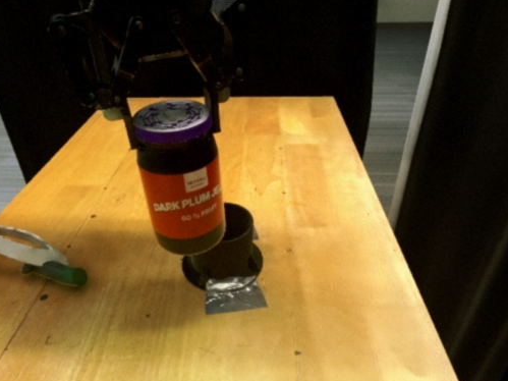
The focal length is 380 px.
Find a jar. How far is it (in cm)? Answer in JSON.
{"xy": [180, 170], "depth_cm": 30.9}
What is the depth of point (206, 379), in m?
0.37
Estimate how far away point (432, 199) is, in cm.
103.1
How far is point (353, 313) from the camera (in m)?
0.43
